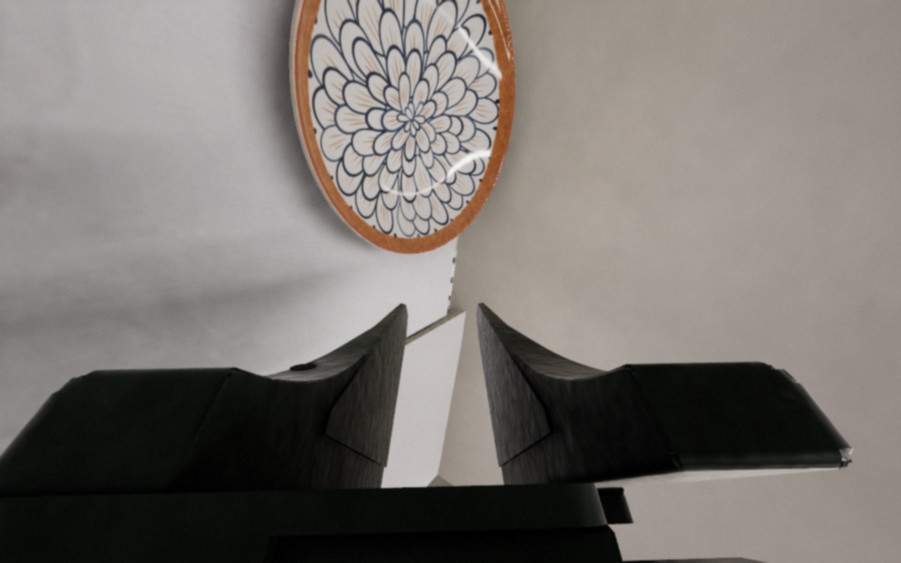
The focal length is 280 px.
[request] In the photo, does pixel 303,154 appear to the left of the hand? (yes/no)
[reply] Yes.
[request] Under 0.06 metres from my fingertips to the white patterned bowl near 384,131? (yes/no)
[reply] No.
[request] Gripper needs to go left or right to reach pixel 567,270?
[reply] Right.
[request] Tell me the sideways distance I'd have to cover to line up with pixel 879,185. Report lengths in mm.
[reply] Right by 307 millimetres.
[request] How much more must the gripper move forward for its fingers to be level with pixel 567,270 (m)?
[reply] 0.125 metres.
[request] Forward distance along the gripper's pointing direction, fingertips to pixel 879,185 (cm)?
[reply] 8.8 centimetres.
